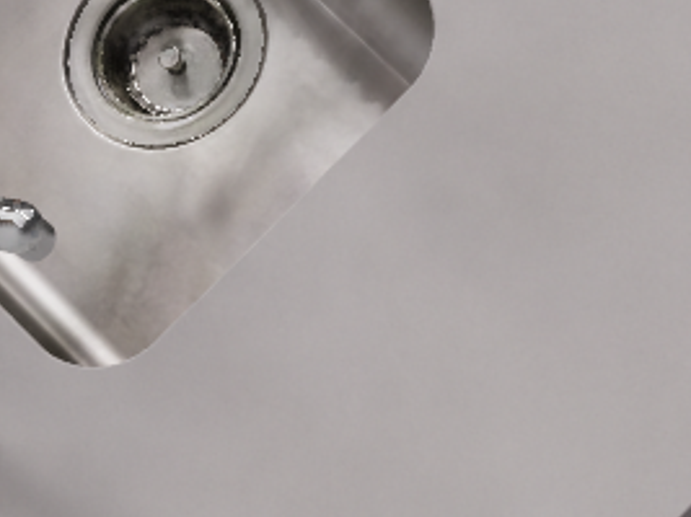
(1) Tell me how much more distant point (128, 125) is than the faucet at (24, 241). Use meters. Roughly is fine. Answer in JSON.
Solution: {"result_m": 0.3}
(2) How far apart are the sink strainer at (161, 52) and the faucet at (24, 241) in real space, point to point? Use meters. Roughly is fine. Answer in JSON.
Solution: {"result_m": 0.4}
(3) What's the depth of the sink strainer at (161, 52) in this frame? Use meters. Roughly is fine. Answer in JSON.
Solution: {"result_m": 2.6}
